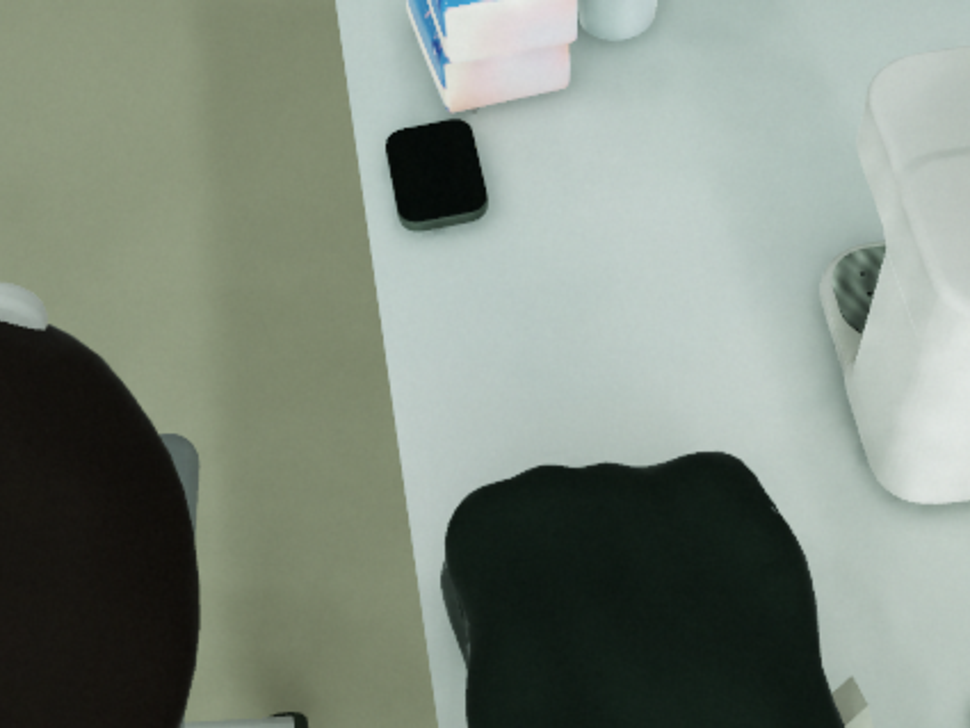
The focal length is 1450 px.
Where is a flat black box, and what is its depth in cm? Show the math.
Position in the image: (443, 197)
Endpoints: (392, 184), (481, 166)
Size in pixels = √((481 - 392)² + (184 - 166)²) = 91 px
Actual size ≈ 7.0 cm
Depth = focal length × actual size / size in pixels = 1450 × 7.0 / 91 = 111.5 cm
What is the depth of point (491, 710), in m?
0.802
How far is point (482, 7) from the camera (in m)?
1.091
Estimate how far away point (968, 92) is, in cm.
84.6
